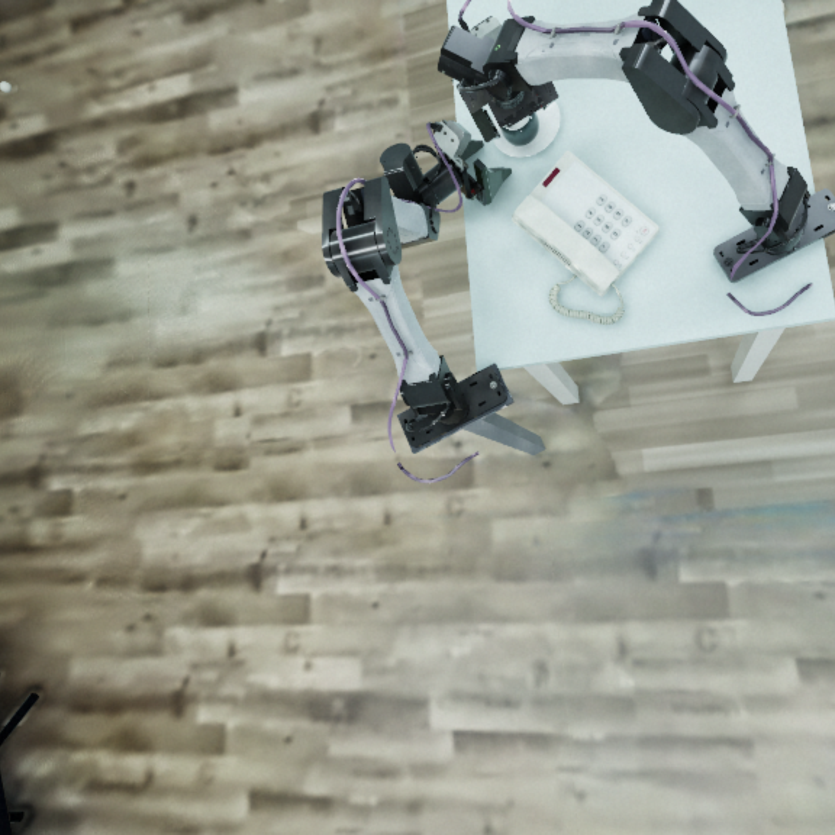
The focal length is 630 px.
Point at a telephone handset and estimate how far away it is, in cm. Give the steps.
Position in the image: (532, 216)
Edges: (520, 203), (614, 282)
Span in pixels = √((614 - 520)² + (282 - 203)²) = 123 px
True span ≈ 21.2 cm
Distance from the camera = focal length · true span / span in pixels = 630 · 21.2 / 123 = 108.6 cm
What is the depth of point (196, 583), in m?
2.134
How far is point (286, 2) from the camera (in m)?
2.365
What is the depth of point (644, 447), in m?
1.792
